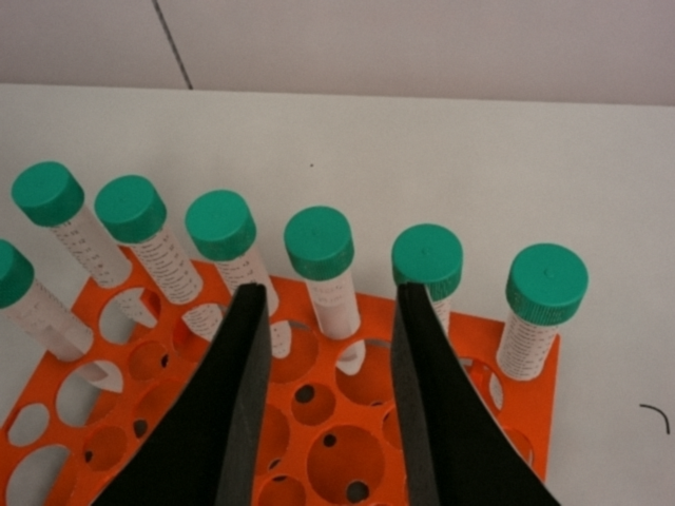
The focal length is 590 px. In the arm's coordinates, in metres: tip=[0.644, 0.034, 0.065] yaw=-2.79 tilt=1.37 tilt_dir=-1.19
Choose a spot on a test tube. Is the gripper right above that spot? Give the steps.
Test tube: pixel (80, 228)
Going straight down, the gripper lands at: (374, 468)
Gap right in the image ≈ -0.109 m
Gap up in the image ≈ 0.073 m
Image right, in the arm's axes = (cos(yaw), sin(yaw)) = (cos(-2.79), sin(-2.79)) = (-0.939, -0.344)
Image up, in the arm's axes = (-sin(yaw), cos(yaw)) = (0.344, -0.939)
Move = gap right × image right + gap up × image up = -0.109 × (-0.939, -0.344) + 0.073 × (0.344, -0.939) = (0.127, -0.031) m
Target = tip + move = (0.644, 0.034) + (0.127, -0.031) = (0.771, 0.003) m
Distance to move = √(0.127² + (-0.031)²) = 0.131 m
Lined up (within 0.02 m)? 0.131 ≥ 0.02, so no
